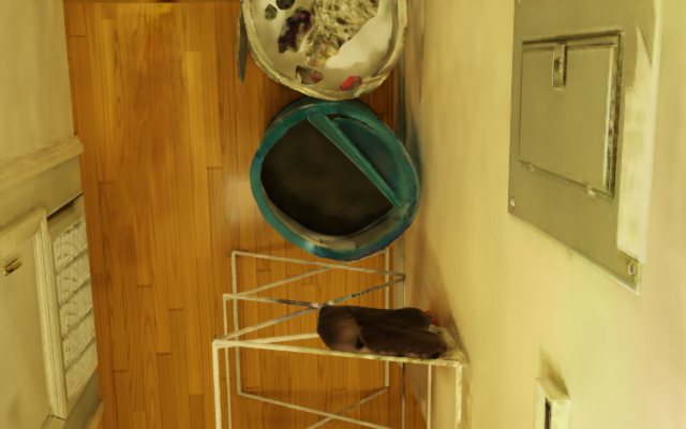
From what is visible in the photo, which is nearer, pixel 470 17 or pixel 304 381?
pixel 470 17

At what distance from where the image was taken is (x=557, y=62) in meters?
1.026

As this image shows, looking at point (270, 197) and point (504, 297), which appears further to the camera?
point (270, 197)

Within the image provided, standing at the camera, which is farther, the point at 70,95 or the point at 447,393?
the point at 70,95

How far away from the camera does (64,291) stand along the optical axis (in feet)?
7.168

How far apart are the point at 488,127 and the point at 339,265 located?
1.008 meters

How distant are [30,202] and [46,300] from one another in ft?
0.905

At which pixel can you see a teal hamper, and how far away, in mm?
(388,178), 2015 mm

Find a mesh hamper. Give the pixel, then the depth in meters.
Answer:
[387, 64], 1.977 meters

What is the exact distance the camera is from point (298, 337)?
5.802 feet

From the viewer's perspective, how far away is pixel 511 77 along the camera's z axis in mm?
1261

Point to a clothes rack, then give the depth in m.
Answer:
(376, 329), 1.673 m

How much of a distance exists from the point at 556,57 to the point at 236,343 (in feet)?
3.283

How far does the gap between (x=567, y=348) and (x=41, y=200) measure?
4.961 ft

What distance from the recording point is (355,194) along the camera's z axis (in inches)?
88.22

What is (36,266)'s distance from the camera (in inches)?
76.91

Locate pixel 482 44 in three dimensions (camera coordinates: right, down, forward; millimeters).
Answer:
(272, -330, 1438)

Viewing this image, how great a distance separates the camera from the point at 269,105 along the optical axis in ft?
8.003

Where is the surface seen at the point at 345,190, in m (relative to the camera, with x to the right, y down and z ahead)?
(0.008, -0.073, 2.233)

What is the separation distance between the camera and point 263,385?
8.649 feet
